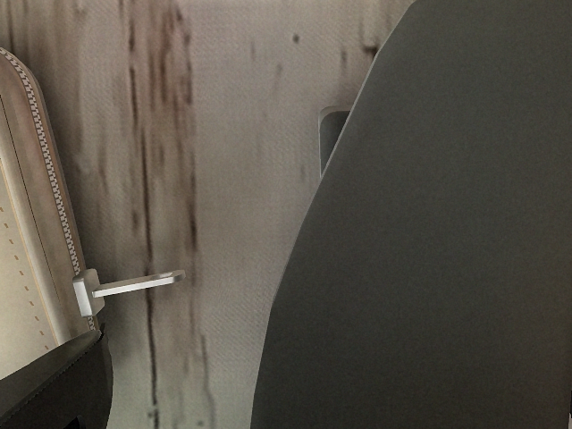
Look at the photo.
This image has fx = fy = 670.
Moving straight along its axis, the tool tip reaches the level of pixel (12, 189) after 2.0 cm.
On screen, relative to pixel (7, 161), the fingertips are lower.
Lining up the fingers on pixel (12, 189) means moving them 6.8 cm left and 2.8 cm up.
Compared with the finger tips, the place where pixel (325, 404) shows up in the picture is lower.
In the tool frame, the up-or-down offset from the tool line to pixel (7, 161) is 3.4 cm up.
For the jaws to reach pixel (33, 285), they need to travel 6.6 cm left, 0.7 cm up and 1.6 cm forward.
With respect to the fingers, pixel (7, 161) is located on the left.
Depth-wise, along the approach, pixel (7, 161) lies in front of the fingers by 2.1 cm.
